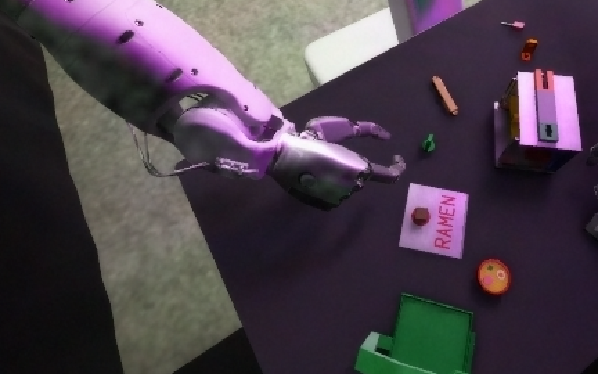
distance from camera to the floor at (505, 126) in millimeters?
556 mm
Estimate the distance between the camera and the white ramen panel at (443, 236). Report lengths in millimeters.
542 mm
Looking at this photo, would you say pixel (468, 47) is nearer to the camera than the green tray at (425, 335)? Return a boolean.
false
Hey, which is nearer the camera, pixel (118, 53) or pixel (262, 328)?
pixel (118, 53)
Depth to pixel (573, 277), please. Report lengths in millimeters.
480 mm
